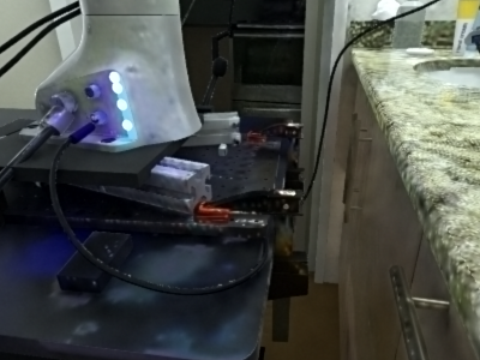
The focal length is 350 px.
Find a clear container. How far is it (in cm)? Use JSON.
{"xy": [407, 30], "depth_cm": 96.0}
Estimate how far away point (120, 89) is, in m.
0.384
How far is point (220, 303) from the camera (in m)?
0.279
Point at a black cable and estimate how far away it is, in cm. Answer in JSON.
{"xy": [83, 249], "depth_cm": 28.0}
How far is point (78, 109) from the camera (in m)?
0.417
